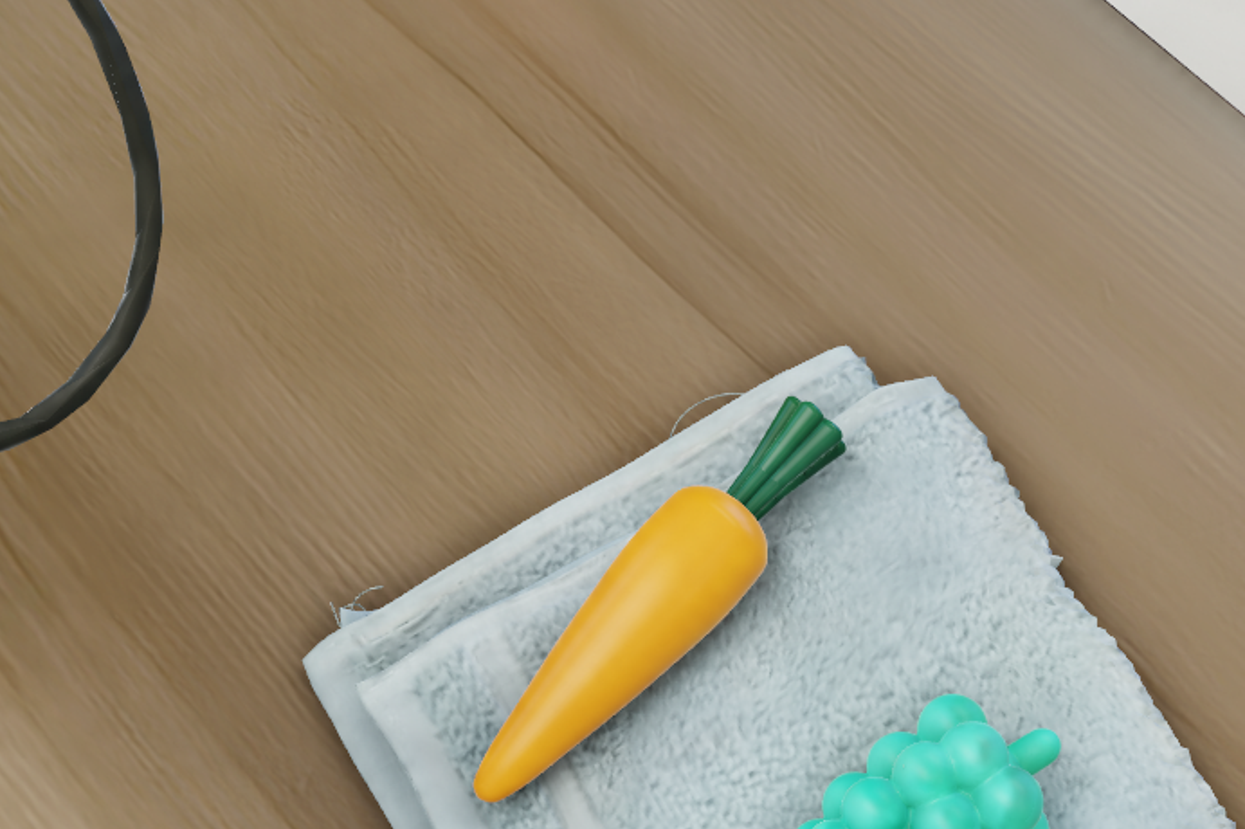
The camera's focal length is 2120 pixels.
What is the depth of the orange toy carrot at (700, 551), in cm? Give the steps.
Actual span ≈ 12.8 cm
Endpoints: (477, 798), (824, 416)
Span in the image = √((824 − 477)² + (798 − 416)²) = 516 px
Distance = focal length × actual span ÷ span in the image = 2120 × 12.8 ÷ 516 = 52.6 cm
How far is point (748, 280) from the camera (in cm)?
60.3
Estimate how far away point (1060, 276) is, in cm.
60.6
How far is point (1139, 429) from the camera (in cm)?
58.6
